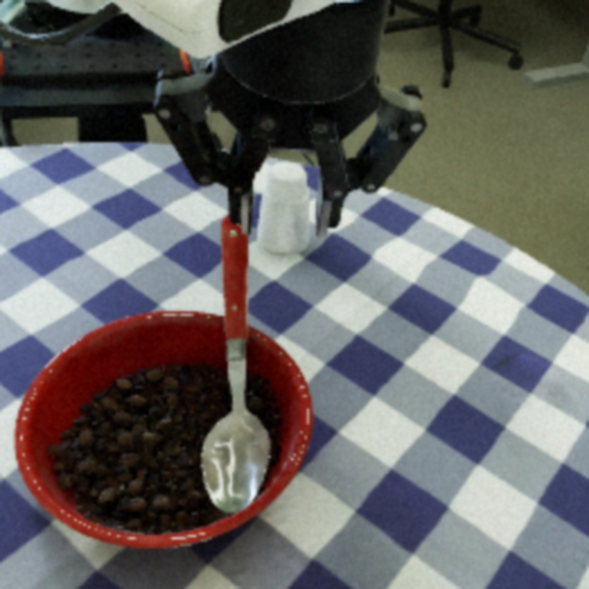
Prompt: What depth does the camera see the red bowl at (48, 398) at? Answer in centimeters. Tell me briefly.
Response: Roughly 40.4 centimetres.

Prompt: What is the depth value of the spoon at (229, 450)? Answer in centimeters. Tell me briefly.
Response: Looks like 41.9 centimetres.

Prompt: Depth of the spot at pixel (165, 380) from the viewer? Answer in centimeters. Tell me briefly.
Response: About 44.0 centimetres.

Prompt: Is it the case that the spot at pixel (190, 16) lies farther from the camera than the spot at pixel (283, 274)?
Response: No

